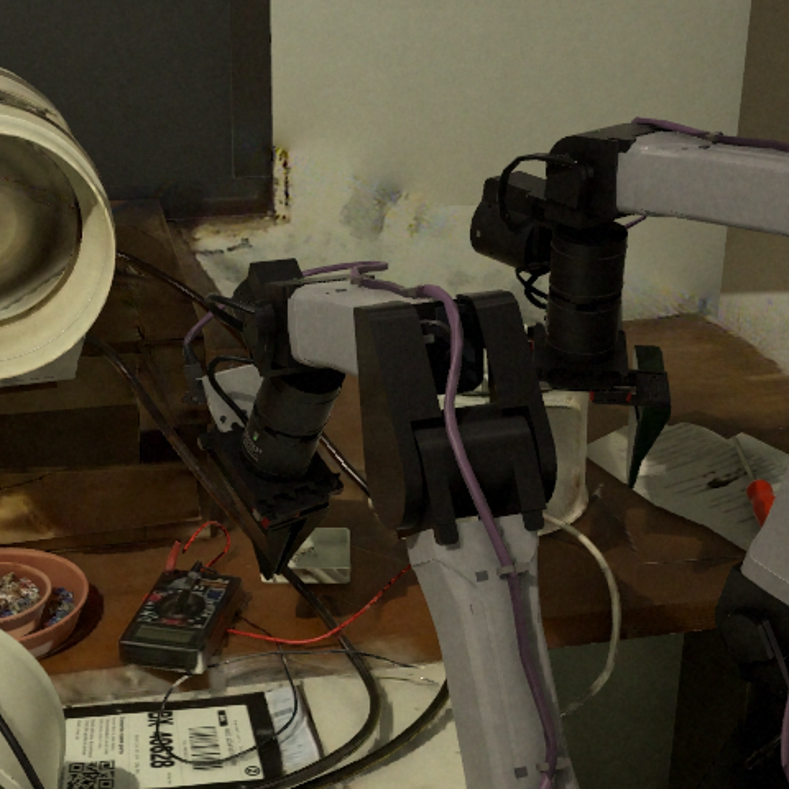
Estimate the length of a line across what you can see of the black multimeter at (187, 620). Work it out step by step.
True size ≈ 7.9 cm
Edge pixels: (134, 614), (228, 626)
Size in the image = sqrt((228 - 134)^2 + (626 - 614)^2) = 95 px
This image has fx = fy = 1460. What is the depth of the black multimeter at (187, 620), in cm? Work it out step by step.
Depth = focal length * true size / size in the image = 1460 * 7.9 / 95 = 121.4 cm
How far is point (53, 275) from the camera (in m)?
1.204
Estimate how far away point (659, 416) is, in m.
1.146
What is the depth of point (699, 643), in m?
2.124
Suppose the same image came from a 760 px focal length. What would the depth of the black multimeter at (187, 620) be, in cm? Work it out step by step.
Depth = focal length * true size / size in the image = 760 * 7.9 / 95 = 63.2 cm
